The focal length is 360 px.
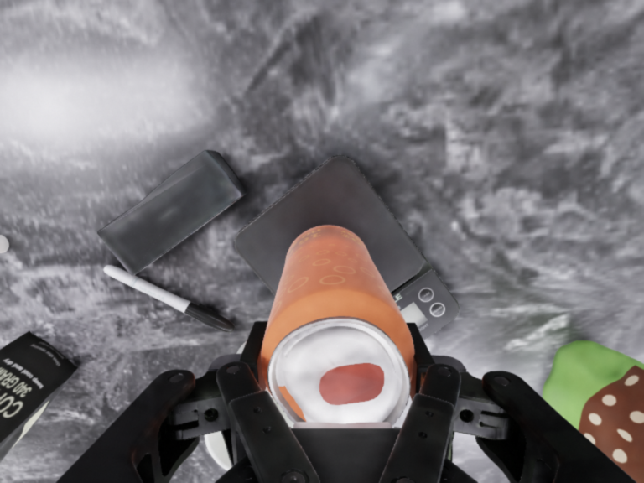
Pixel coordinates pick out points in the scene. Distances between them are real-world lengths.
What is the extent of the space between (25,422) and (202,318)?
0.167m

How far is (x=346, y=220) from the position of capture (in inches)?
12.13

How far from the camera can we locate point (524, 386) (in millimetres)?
121

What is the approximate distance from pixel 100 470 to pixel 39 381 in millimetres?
333

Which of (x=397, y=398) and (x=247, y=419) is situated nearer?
(x=247, y=419)

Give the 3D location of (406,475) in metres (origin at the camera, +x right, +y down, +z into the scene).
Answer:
(0.019, 0.054, 0.083)

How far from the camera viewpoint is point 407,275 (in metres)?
0.319

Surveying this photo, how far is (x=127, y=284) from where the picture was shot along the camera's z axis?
1.119 feet

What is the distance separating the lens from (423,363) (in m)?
0.139

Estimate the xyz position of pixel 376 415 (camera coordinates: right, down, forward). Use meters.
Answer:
(0.021, 0.067, 0.137)

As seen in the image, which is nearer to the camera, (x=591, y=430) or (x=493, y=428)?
(x=493, y=428)

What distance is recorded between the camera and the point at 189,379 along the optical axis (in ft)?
0.406

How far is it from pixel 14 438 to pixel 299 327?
0.340 m

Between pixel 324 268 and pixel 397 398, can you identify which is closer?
pixel 397 398

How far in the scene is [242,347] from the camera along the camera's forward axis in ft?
1.155

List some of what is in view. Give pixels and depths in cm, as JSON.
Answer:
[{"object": "dark grey eraser", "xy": [205, 176], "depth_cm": 29.8}, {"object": "orange can", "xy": [329, 329], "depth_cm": 12.9}]

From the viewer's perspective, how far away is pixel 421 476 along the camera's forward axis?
3.24 inches

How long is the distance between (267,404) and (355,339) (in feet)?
0.130
